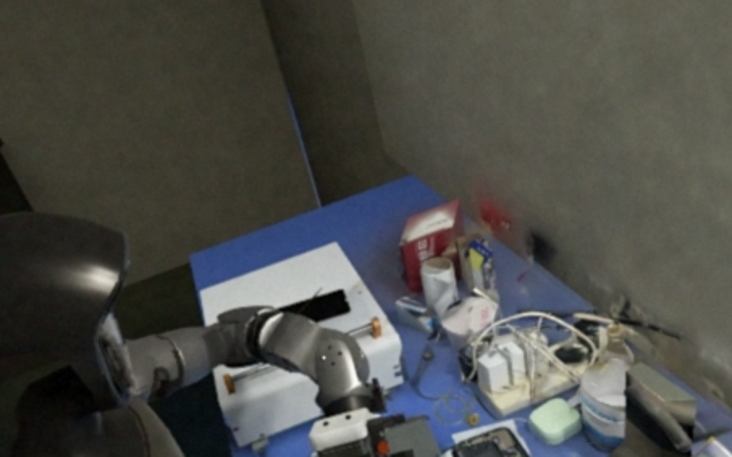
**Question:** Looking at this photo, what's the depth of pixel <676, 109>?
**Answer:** about 67.1 cm

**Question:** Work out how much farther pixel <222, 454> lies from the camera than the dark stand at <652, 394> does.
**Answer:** about 124.8 cm

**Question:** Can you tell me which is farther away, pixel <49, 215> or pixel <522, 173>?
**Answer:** pixel <522, 173>

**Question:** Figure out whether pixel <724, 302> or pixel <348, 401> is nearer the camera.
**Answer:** pixel <348, 401>

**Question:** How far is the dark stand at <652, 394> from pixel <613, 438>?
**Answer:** about 15.1 cm

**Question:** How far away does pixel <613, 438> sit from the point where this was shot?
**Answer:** about 72.4 cm

